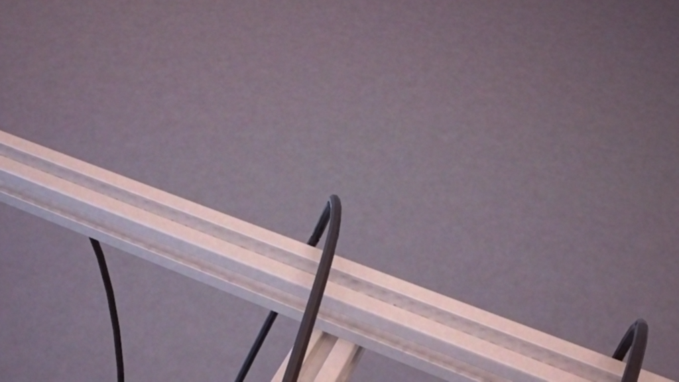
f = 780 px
Say the depth of the spot at pixel 295,225.
136 cm, roughly.

Judging from the image, how far is the spot at pixel 328,340 from the spot at pixel 295,225?
Around 107 cm, point to point.

Camera-to-spot at pixel 32,352 range?
Around 111 cm.

distance from camera to the spot at pixel 555,255?
Depth: 135 cm.

Which one is more in the foreground, the spot at pixel 199,113 or the spot at pixel 646,326?
The spot at pixel 646,326 sits closer.

How much distance separates the camera from the spot at pixel 328,340?
Looks like 29 cm.

